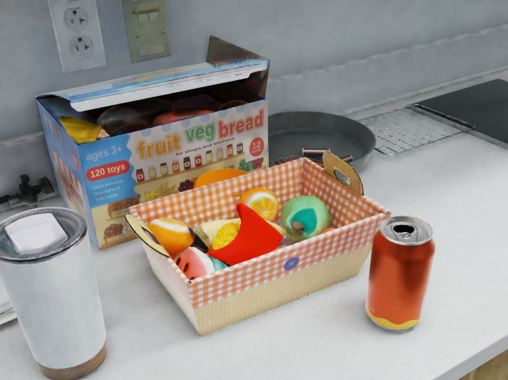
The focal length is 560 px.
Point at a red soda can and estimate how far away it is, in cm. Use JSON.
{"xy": [398, 292], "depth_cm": 59.9}
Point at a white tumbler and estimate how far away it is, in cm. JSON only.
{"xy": [55, 280], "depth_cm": 50.7}
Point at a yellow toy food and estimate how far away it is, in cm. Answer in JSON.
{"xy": [225, 234], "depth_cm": 66.8}
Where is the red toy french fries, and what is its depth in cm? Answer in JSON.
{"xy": [257, 230], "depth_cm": 67.3}
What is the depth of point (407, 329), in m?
0.640
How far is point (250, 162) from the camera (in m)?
0.849
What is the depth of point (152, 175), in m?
0.766
